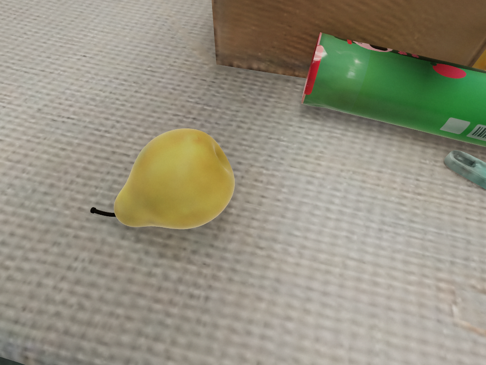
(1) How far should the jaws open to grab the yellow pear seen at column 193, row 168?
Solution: 8.4 cm
